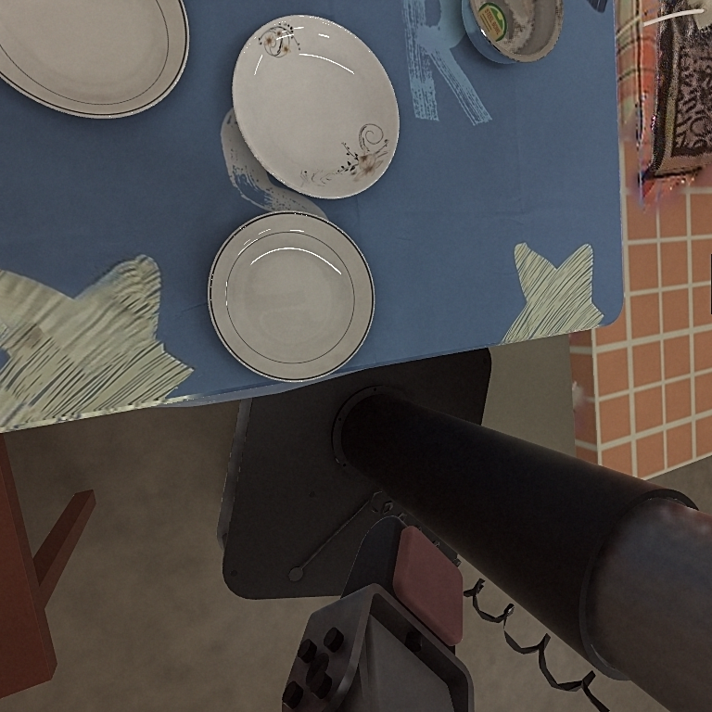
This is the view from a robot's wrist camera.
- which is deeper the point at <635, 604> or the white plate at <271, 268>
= white plate at <271, 268>
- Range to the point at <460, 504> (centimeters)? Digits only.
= 48.6
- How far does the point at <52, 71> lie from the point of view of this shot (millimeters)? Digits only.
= 361
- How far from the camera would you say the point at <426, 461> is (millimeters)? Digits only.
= 569
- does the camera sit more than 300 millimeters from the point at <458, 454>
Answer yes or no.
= yes
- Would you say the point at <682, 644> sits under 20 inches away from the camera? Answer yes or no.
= yes
